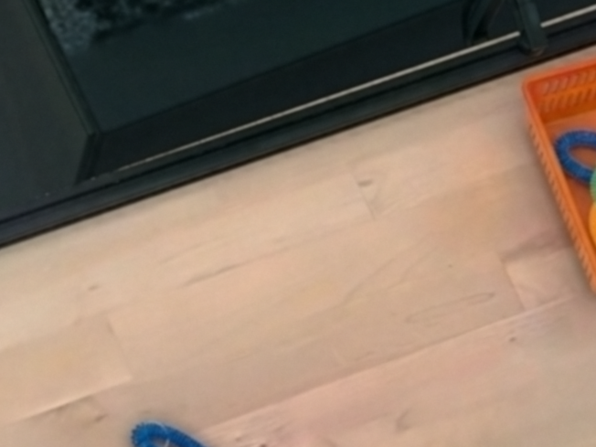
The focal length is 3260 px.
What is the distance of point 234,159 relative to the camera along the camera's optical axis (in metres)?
2.145

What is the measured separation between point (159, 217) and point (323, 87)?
0.483 m

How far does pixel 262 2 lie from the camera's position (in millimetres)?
2527

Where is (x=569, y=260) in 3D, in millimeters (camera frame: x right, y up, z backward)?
(181, -25, -2182)

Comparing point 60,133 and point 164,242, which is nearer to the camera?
point 164,242

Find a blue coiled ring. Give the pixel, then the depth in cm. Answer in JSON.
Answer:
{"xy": [143, 441], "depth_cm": 207.4}

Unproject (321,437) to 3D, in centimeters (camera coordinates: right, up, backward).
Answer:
(1.5, -13.8, -210.6)

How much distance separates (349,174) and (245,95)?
14.51 inches

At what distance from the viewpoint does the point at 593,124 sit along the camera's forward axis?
7.279 ft

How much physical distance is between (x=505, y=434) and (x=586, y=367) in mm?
75

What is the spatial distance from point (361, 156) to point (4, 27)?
50.1cm

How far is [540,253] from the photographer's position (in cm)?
218.0

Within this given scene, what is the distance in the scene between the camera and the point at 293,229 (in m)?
2.156

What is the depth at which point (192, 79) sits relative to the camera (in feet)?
8.178

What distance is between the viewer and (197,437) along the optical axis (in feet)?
6.862

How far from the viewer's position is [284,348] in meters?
2.124

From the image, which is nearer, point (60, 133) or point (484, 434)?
point (484, 434)
